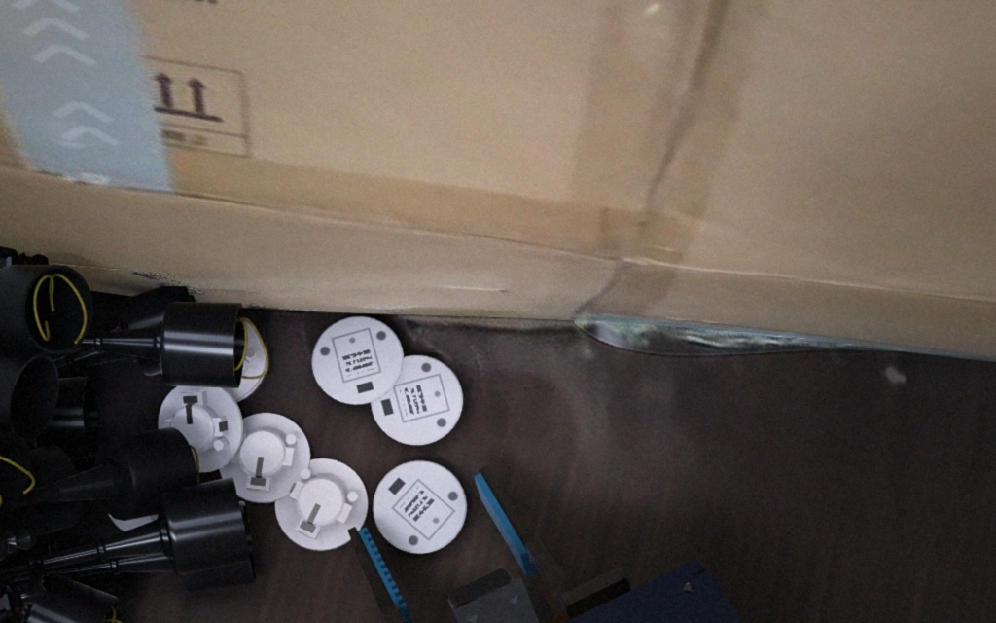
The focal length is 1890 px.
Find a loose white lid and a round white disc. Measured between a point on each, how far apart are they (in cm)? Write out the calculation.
Loose white lid: pixel (323, 487), depth ≈ 78.7 cm
Round white disc: pixel (416, 496), depth ≈ 78.8 cm
Offset in the image plane ≈ 3.9 cm
Depth offset = 78.8 − 78.7 = 0.1 cm
Total distance = √(offset in the image plane² + depth offset²) = √(3.9² + 0.1²) = 3.9 cm
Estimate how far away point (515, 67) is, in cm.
54.9
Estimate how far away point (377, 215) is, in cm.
63.9
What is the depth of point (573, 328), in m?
0.823
